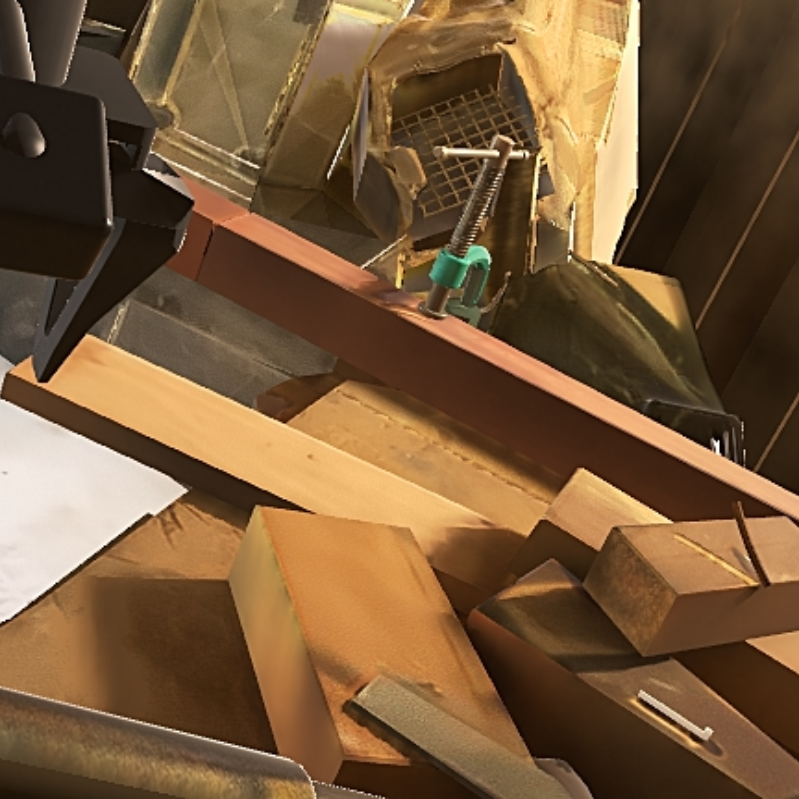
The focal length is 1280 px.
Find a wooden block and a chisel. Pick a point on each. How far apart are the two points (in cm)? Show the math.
Wooden block: at (794, 592), depth ≈ 58.6 cm
Chisel: at (461, 753), depth ≈ 45.6 cm
Offset across the image ≈ 17.3 cm
Depth offset = 58.6 - 45.6 = 13.0 cm
Distance = √(offset across the image² + depth offset²) = √(17.3² + 13.0²) = 21.6 cm
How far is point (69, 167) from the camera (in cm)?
28.6
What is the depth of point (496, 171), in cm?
78.6
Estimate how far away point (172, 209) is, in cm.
37.2
